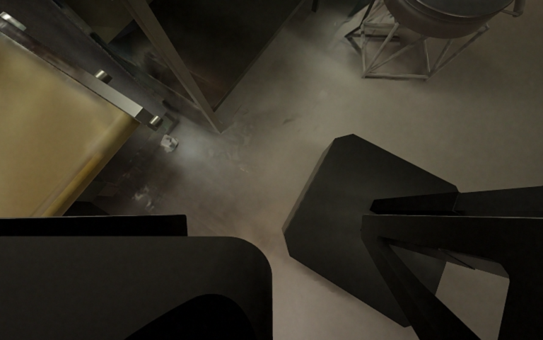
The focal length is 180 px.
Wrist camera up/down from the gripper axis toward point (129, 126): up
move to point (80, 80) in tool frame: left 31.4 cm, up 15.1 cm, forward 21.0 cm
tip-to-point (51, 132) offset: left 35.6 cm, up 6.7 cm, forward 19.5 cm
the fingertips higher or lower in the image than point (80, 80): lower
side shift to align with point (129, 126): left 24.2 cm
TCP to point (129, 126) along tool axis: 21.0 cm
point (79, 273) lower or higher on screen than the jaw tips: lower
